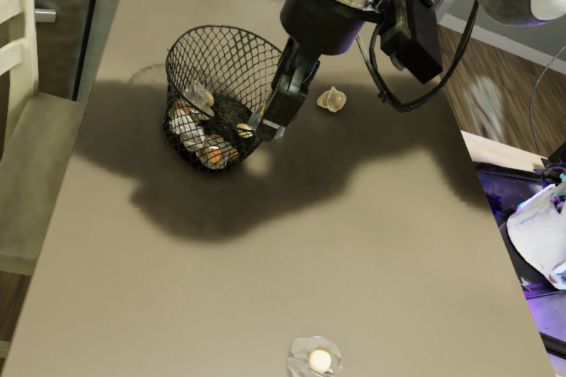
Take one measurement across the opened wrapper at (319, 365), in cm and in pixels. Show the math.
Physical span ≈ 5.4 cm
Opposite edges: (289, 357), (339, 371)
Span in the image = √((339 - 289)² + (371 - 357)²) = 52 px
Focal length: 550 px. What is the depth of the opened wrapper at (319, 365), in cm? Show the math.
Distance = focal length · physical span / span in the image = 550 · 5.4 / 52 = 57.1 cm
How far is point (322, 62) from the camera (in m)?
0.991
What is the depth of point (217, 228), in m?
0.645
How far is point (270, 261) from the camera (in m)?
0.645
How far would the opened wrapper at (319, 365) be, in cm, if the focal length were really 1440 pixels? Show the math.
Distance = focal length · physical span / span in the image = 1440 · 5.4 / 52 = 149.5 cm
